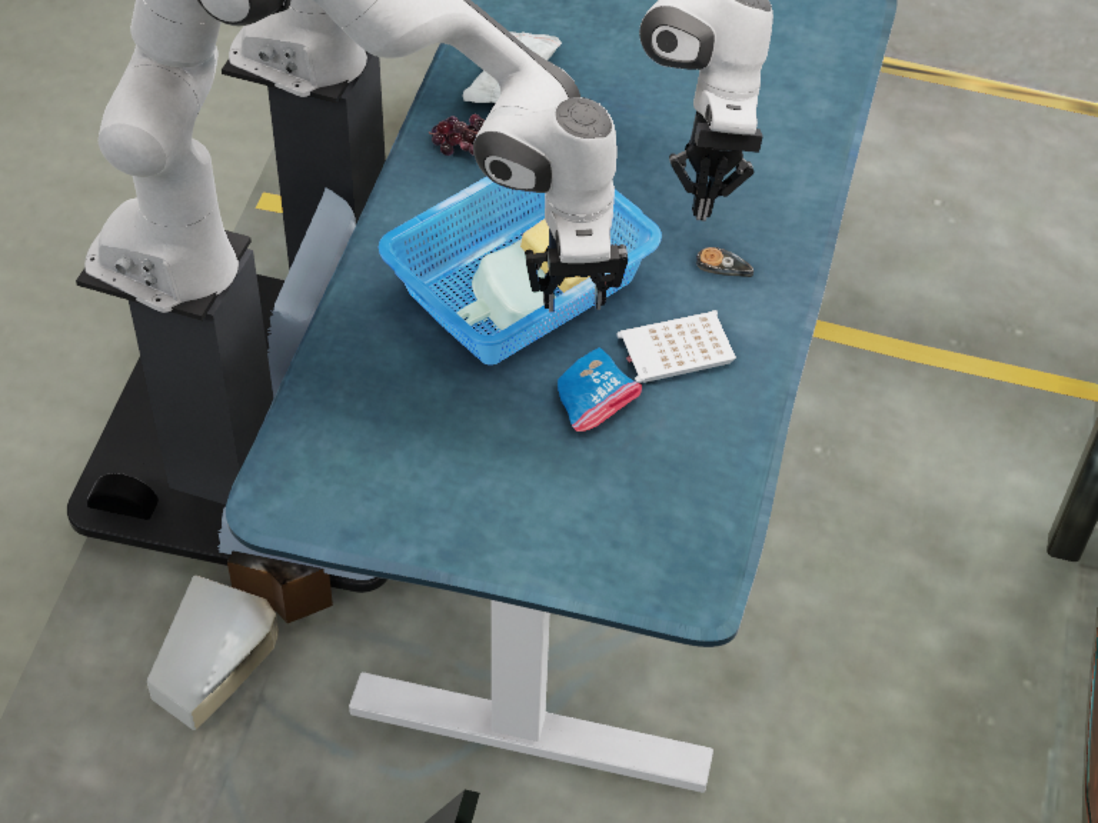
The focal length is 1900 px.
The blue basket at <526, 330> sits two hundred sixty-eight centimetres from the camera.
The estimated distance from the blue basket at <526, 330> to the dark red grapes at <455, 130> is forty-six centimetres.
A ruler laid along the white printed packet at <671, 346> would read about fifteen centimetres.
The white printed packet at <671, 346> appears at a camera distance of two hundred seventy-three centimetres.
